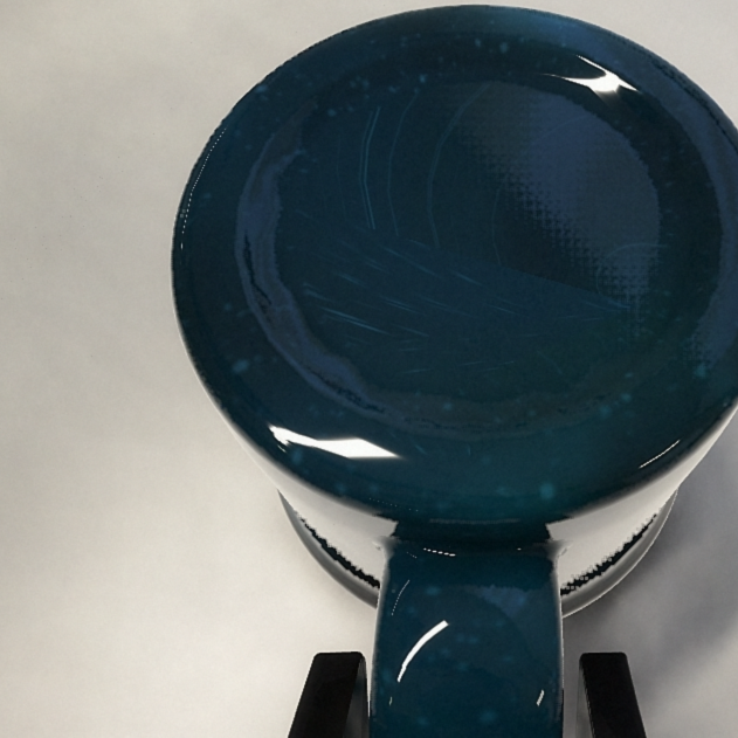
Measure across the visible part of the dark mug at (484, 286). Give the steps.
Actual size: about 12.4 cm
Endpoints: (359, 24), (624, 577)
Size in pixels = sqrt((624 - 359)^2 + (577 - 24)^2) = 613 px
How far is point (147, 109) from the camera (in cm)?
25.0
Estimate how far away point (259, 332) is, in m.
0.109
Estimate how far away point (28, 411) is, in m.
0.201
